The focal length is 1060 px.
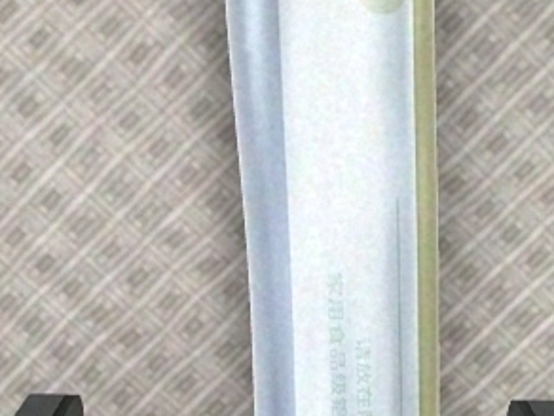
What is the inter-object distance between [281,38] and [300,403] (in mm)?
65

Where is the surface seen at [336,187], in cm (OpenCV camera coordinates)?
(1.0, -0.4, 18.2)

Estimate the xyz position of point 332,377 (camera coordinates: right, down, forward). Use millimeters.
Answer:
(10, 30, 188)

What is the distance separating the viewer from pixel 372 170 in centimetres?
18.2

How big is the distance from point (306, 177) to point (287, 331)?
0.03 m

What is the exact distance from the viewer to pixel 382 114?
181 millimetres

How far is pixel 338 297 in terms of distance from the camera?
0.608 feet

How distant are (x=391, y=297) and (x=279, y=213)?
2.5 centimetres

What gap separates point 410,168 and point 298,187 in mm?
20

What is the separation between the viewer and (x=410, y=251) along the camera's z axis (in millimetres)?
188

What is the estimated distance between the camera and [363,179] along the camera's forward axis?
0.18 metres

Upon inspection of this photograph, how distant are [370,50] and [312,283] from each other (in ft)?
0.14

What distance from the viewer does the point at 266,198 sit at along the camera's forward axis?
0.19 metres

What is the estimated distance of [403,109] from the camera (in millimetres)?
183

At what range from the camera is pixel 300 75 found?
179mm

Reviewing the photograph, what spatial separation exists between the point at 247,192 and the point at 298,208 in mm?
14

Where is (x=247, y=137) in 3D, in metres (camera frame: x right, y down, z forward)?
(-0.005, -0.012, 0.190)

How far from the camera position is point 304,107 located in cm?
18.0
